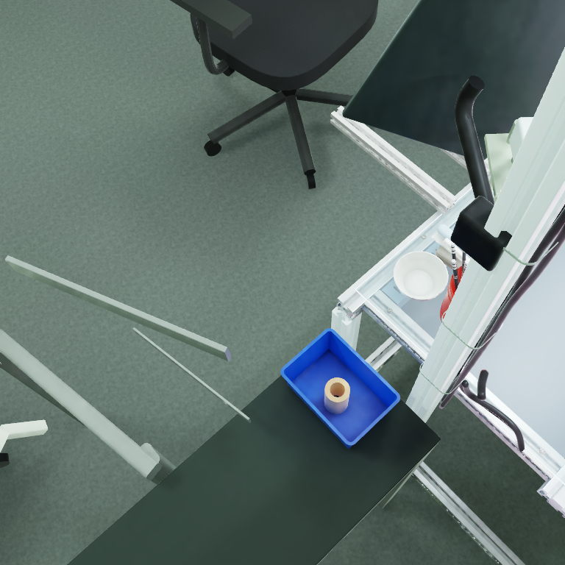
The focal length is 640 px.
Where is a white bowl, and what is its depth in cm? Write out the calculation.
Pixel: (424, 278)
Opposite edges: (401, 256), (439, 294)
Size in the image = sqrt((439 - 401)**2 + (294 - 256)**2) = 54 px
True size ~ 9.1 cm
Depth = focal length * true size / size in the image = 640 * 9.1 / 54 = 107.9 cm
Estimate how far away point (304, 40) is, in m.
1.790
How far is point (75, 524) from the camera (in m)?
1.722
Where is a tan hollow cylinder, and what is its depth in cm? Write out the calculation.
Pixel: (330, 386)
Opposite edges: (324, 395), (349, 395)
Size in the image = 349 - 324 = 25 px
True size ~ 3.9 cm
Depth = focal length * true size / size in the image = 640 * 3.9 / 25 = 99.8 cm
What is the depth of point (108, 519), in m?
1.723
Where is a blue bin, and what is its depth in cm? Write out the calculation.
Pixel: (313, 377)
Opposite edges: (303, 348), (375, 423)
Size in the image = sqrt((375 - 303)**2 + (423 - 348)**2) = 104 px
True size ~ 17.3 cm
Depth = focal length * true size / size in the image = 640 * 17.3 / 104 = 106.5 cm
